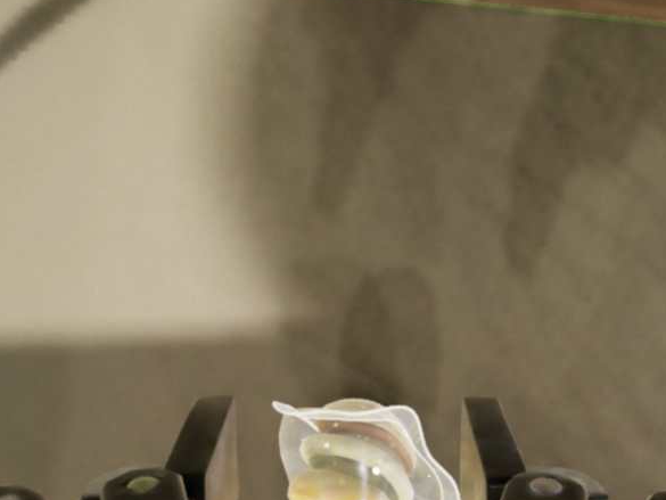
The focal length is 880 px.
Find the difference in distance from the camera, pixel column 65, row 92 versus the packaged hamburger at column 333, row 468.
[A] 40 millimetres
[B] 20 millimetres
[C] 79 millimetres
[C]
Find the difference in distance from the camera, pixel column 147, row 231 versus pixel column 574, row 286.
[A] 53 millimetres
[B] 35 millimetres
[B]
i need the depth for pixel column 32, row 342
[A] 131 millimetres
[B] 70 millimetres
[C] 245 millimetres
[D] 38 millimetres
[C]
